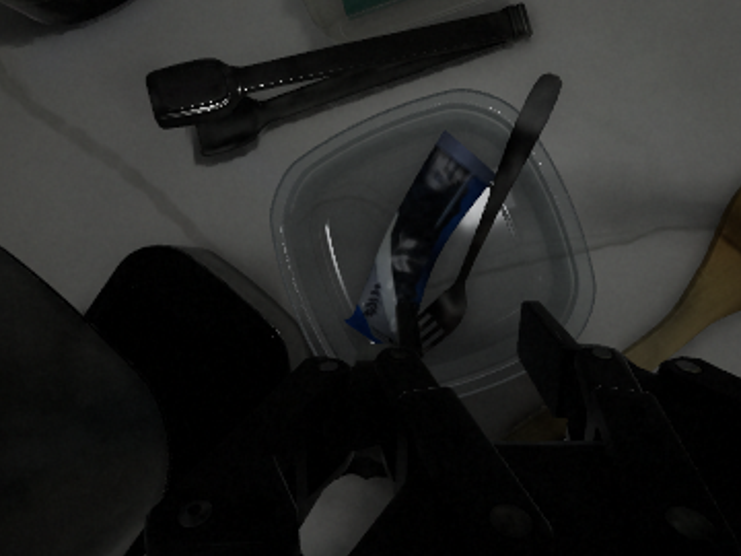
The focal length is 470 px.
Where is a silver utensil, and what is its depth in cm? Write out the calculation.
Pixel: (202, 101)
Endpoints: (155, 119), (530, 25)
Size in pixels = √((530 - 155)² + (119 - 25)²) = 387 px
True size ≈ 23.8 cm
Depth = focal length × true size / size in pixels = 470 × 23.8 / 387 = 28.9 cm
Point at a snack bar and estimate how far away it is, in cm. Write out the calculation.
Pixel: (431, 211)
Endpoints: (364, 335), (469, 152)
Size in pixels = √((469 - 364)² + (335 - 152)²) = 211 px
True size ≈ 13.3 cm
Depth = focal length × true size / size in pixels = 470 × 13.3 / 211 = 29.6 cm
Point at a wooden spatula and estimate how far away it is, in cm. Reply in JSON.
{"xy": [737, 270], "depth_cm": 27.5}
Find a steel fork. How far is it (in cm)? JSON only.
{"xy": [544, 97], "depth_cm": 24.6}
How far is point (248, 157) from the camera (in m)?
0.342
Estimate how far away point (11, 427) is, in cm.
11.5
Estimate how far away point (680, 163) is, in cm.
29.0
